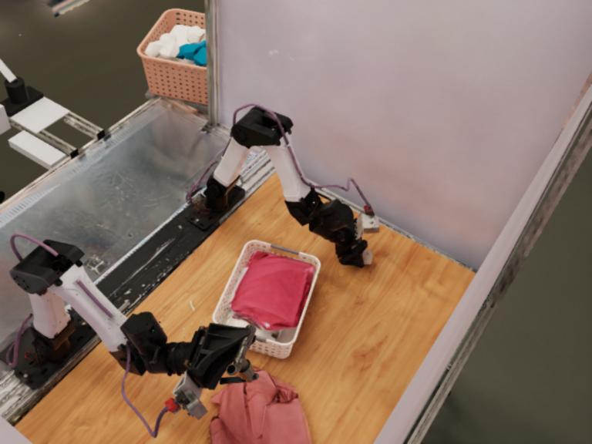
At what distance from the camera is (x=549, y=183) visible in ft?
5.04

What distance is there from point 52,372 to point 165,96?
1.09 metres

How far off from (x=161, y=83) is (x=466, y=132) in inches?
42.70

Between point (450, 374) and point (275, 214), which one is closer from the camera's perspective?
point (450, 374)

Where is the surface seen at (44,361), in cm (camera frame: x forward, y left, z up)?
(147.9, 59.5, -33.1)

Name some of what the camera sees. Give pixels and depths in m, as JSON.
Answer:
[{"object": "white plastic basket", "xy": [284, 351], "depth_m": 1.563}, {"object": "pink basket", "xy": [149, 60], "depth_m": 2.076}, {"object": "crimson cloth", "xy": [284, 281], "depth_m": 1.592}, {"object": "dark grey water faucet", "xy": [243, 365], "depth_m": 1.119}]

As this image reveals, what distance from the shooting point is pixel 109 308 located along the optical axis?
1.19 metres

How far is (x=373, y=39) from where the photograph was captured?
1583mm

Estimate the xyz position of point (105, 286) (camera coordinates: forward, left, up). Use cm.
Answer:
(164.9, 50.3, -17.0)

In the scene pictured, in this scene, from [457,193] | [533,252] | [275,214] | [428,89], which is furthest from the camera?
[533,252]

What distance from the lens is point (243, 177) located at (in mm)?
1965

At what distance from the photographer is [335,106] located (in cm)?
179.4

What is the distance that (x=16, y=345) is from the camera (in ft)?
4.57

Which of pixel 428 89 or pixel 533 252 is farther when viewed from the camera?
pixel 533 252

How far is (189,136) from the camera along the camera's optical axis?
2073 mm

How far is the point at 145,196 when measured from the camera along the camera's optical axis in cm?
187.6

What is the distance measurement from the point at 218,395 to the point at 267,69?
955 mm

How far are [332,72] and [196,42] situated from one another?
67.7cm
